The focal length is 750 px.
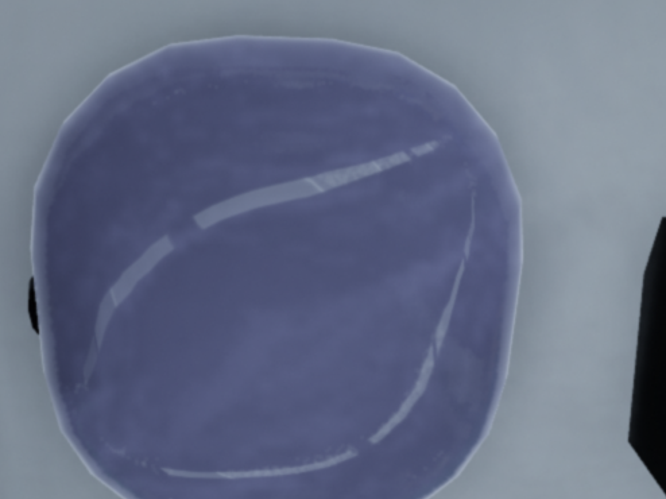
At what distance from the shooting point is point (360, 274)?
0.068m

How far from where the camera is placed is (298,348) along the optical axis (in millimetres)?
70

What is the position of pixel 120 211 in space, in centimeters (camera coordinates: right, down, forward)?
(-1.9, -0.3, 6.7)

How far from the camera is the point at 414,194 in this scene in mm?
67

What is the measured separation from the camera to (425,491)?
8.1 centimetres

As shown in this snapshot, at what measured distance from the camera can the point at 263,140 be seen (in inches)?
2.58

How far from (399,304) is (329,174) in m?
0.014

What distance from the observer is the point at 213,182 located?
0.066 m

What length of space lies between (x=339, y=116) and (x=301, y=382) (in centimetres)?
2.5

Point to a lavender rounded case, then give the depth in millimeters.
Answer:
(196,298), 68 millimeters

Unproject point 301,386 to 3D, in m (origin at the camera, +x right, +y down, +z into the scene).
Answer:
(-0.003, 0.013, 0.072)

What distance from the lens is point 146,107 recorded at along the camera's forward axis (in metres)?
0.066

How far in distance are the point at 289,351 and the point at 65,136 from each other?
29 mm

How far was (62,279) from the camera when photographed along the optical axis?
70mm
